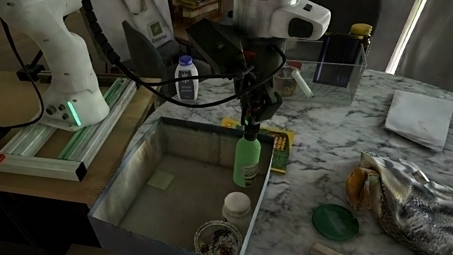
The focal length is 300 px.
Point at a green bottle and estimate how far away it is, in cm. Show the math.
Position in the image: (248, 178)
Edges: (235, 149), (259, 153)
Apparent size = sqrt((259 - 235)^2 + (153 - 149)^2) = 24 px
Actual size: about 4.8 cm
Distance = focal length * actual size / apparent size = 300 * 4.8 / 24 = 60.0 cm
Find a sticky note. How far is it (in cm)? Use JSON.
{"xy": [155, 181], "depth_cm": 70.8}
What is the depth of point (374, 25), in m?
1.620
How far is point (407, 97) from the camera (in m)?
0.877
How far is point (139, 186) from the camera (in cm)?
68.7
